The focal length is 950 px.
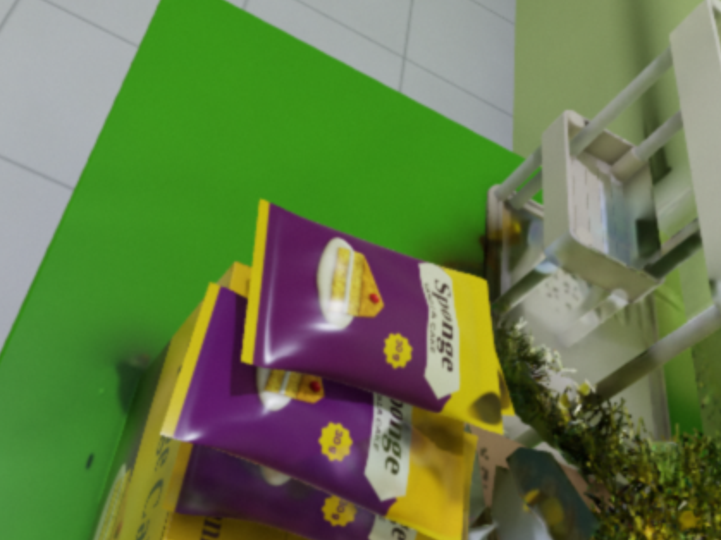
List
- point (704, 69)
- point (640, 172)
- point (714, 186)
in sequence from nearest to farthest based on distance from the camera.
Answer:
point (714, 186), point (704, 69), point (640, 172)

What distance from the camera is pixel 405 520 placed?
1.474ft

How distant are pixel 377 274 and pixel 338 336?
4.6cm

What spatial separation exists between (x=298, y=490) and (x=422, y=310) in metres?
0.108

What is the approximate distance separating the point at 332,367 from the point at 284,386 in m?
0.025

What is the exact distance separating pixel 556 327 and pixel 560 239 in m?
0.141

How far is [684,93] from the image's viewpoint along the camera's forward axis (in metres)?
0.770

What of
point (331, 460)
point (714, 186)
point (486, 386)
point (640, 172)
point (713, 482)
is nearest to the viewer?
point (331, 460)

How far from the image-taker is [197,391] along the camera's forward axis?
0.443 metres

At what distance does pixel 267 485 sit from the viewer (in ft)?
1.525

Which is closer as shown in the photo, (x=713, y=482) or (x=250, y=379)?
(x=250, y=379)

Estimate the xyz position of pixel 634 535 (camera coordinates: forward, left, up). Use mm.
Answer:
(541, -152, -148)

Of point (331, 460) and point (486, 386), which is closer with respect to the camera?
point (331, 460)

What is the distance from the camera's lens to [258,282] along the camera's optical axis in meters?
0.460

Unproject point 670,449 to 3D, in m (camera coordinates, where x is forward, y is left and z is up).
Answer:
(0.640, -0.204, -0.118)

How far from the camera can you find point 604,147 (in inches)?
37.12

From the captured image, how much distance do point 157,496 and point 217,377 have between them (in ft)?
0.298

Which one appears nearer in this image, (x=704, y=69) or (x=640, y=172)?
(x=704, y=69)

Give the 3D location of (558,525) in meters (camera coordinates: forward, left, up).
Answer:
(0.545, -0.111, -0.143)

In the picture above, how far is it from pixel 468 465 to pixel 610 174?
1.674 ft

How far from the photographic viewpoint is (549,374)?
74.2cm

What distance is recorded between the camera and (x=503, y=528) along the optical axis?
53.8 centimetres

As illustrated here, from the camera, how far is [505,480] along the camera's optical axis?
566 millimetres
